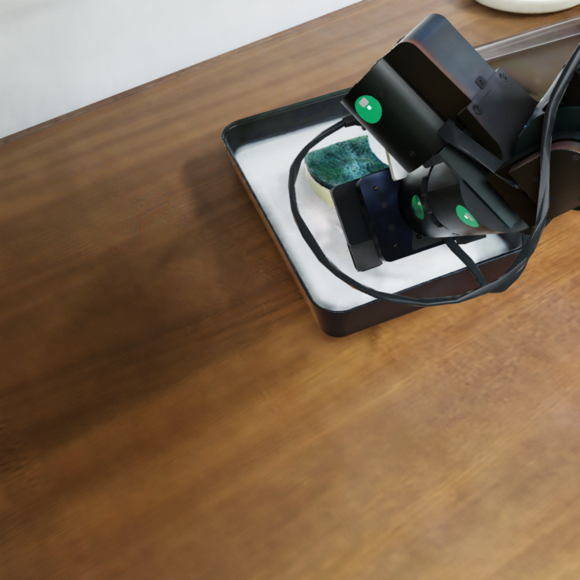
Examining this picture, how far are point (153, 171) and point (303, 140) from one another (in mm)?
160

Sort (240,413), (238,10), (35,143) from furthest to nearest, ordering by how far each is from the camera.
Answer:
(238,10) > (35,143) > (240,413)

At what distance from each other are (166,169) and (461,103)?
1.253 feet

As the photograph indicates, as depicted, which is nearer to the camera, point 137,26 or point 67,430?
point 67,430

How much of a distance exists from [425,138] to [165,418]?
0.262m

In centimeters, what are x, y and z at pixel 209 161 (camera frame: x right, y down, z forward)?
(-8.5, -13.5, 62.3)

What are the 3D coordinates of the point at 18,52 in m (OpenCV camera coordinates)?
(-0.292, -0.256, 0.638)

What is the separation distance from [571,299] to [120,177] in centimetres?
44.4

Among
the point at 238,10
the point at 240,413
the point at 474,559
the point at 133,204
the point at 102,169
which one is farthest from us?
the point at 238,10

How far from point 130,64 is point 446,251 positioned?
17.97 inches

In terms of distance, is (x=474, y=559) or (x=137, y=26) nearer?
(x=474, y=559)

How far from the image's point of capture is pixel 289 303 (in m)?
0.488

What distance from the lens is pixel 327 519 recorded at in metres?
0.372

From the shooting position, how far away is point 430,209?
14.94 inches

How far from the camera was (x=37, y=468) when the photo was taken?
1.349ft

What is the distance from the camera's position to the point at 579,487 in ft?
1.219

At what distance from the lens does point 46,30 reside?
63.9 cm

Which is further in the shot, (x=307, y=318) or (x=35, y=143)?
(x=35, y=143)

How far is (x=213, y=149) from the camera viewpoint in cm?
63.6

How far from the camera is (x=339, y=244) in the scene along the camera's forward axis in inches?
20.10

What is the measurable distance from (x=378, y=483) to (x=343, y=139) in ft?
1.176

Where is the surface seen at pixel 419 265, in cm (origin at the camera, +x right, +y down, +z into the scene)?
(10.7, -2.0, 48.7)

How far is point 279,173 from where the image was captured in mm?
581
